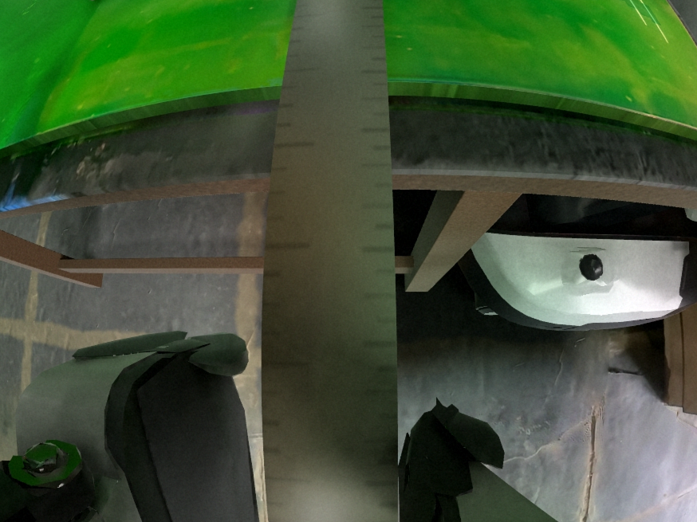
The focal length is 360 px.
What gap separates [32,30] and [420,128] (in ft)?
0.969

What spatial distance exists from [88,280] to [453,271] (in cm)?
107.1

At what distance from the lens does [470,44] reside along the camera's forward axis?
0.391 feet

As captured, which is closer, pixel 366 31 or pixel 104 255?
pixel 366 31

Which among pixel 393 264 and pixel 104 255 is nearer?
pixel 393 264

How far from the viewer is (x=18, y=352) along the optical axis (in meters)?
0.941

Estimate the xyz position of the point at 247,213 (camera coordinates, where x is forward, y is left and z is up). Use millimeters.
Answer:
(998, 287, 136)

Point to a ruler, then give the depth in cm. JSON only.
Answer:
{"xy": [350, 223], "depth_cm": 7.9}

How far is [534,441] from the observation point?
0.797 meters

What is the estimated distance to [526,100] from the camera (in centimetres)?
11.8

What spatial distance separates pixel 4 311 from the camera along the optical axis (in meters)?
0.987

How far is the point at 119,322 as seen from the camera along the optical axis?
3.096 ft

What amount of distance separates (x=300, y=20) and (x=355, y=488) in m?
0.127

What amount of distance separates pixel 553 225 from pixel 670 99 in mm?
642

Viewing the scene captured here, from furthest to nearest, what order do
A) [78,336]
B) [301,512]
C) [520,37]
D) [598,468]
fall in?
[78,336], [598,468], [520,37], [301,512]

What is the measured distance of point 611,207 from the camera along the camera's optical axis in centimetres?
59.3

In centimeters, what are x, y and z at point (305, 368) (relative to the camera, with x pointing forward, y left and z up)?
(7.2, 0.9, -2.2)

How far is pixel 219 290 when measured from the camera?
949mm
